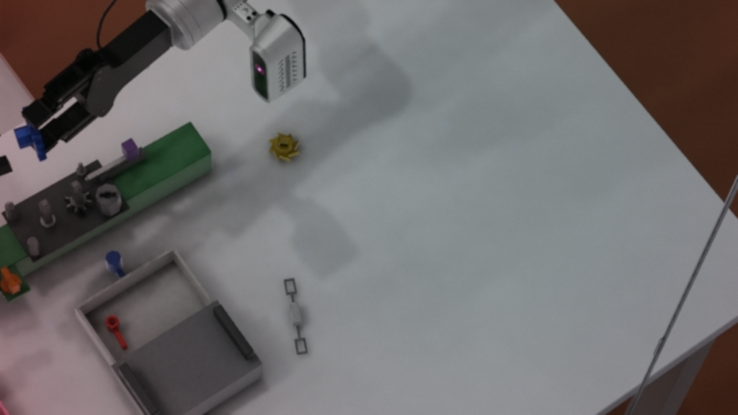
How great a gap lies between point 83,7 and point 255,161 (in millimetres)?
969

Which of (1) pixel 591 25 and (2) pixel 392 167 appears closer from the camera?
(2) pixel 392 167

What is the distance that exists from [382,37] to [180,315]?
35.7 centimetres

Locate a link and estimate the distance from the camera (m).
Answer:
(292,307), 2.080 m

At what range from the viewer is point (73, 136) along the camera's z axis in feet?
6.34

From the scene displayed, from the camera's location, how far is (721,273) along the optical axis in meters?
2.13

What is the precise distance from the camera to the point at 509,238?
2132 mm

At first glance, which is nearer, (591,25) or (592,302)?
(592,302)

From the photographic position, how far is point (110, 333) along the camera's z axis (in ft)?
6.78

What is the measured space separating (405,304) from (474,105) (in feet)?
0.73

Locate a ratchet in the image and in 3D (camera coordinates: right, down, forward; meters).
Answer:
(276, 150), at (-0.090, -0.055, 2.151)

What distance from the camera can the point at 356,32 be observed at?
2.21 m

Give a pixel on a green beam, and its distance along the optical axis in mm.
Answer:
(101, 186), 2060 mm

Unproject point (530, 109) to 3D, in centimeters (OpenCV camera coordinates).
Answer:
(15.9, -9.6, 218.8)

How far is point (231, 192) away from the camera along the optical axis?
84.21 inches

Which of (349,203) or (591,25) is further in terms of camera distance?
(591,25)

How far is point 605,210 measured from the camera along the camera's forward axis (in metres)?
2.15

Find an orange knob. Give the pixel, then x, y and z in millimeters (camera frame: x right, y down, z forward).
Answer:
(14,285), at (-324, 71, 2031)

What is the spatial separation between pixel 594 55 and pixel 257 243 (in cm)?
39.2

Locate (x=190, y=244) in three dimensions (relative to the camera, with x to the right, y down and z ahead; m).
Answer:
(-0.170, 0.035, 2.115)

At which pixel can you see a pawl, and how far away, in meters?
(110, 319), 2.060 meters

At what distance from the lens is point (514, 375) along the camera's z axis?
2076 millimetres
